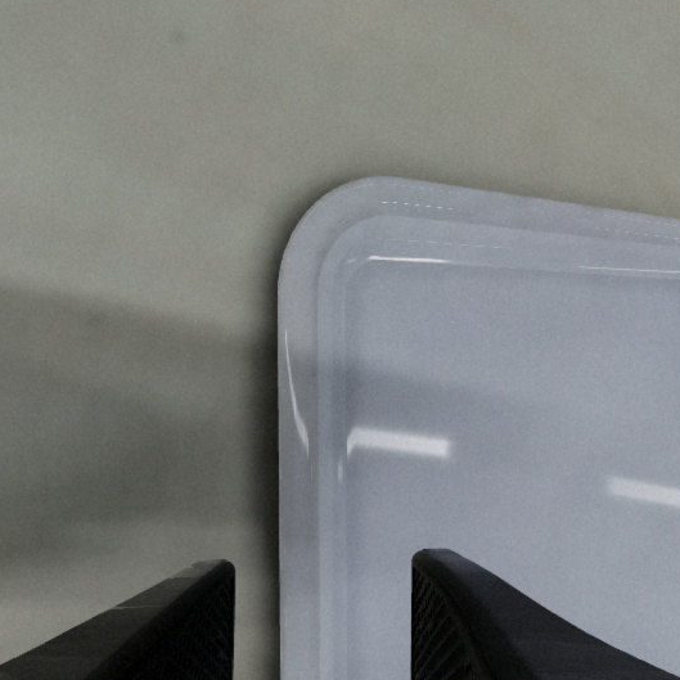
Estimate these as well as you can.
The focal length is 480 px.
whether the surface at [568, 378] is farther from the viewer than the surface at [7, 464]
yes
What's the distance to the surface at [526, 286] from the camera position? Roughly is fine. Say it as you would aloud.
fifteen centimetres
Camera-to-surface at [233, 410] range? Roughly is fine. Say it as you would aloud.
twelve centimetres
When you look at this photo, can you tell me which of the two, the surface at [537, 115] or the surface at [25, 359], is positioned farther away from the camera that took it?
the surface at [537, 115]
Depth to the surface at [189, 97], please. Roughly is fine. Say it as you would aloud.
twelve centimetres
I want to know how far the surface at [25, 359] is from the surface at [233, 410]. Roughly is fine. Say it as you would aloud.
five centimetres
